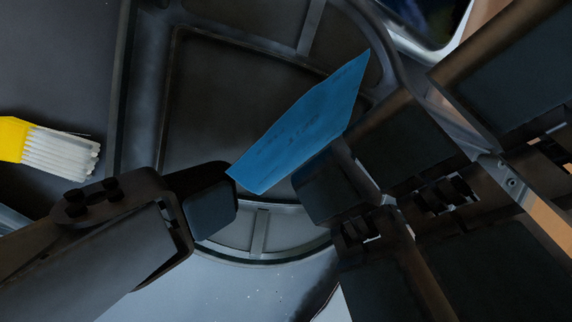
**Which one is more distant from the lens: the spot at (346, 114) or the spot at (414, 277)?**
spot at (346, 114)

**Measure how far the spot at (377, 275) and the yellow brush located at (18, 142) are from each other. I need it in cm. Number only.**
18.1

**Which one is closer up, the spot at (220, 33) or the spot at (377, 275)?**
spot at (377, 275)

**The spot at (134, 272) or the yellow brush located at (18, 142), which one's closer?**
spot at (134, 272)

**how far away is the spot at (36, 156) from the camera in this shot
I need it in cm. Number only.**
10.4

